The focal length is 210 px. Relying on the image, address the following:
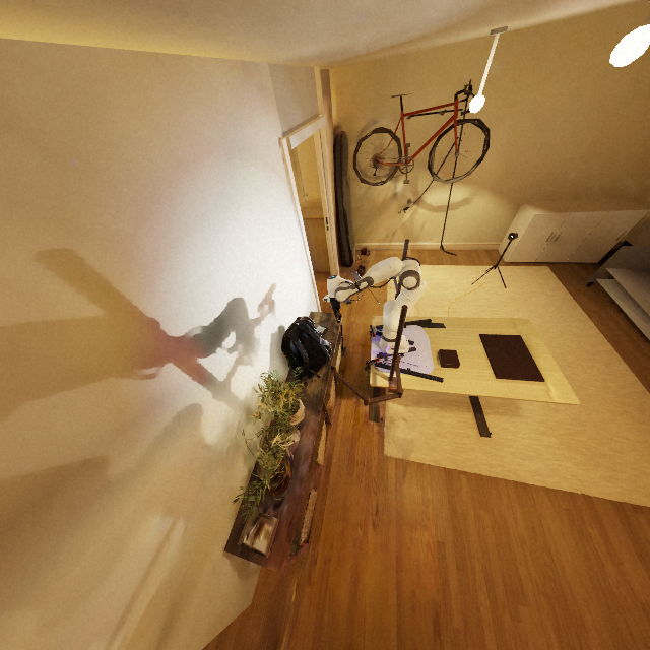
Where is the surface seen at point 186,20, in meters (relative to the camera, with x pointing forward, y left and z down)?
(0.452, 0.305, -0.669)

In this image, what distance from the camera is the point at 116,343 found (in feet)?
1.898

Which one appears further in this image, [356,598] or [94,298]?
[356,598]

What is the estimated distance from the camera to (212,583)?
3.427 ft

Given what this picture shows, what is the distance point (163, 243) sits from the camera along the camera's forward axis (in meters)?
0.684

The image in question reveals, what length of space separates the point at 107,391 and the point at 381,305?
3056mm

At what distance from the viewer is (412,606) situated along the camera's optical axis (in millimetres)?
1366

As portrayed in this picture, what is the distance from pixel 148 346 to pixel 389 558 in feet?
6.994

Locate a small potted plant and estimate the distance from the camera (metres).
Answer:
(261, 468), 1.246 metres

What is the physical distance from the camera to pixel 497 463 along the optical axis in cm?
177.7

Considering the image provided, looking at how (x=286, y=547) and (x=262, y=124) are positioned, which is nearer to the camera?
(x=286, y=547)

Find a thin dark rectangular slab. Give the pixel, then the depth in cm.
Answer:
(503,347), 149.1 cm

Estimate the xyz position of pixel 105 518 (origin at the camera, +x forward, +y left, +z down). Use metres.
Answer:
(0.582, 0.623, 0.548)

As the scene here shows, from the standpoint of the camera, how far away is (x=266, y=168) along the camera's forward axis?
125.2cm

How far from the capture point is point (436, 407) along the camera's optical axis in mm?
2128

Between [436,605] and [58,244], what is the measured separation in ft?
8.507

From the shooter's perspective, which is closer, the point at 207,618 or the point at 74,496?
the point at 74,496

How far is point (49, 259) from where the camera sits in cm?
45.0

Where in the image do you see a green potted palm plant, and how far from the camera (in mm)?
(289, 395), 1193 mm

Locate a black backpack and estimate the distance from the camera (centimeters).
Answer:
(312, 359), 164.7 centimeters

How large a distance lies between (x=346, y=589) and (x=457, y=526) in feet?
3.045
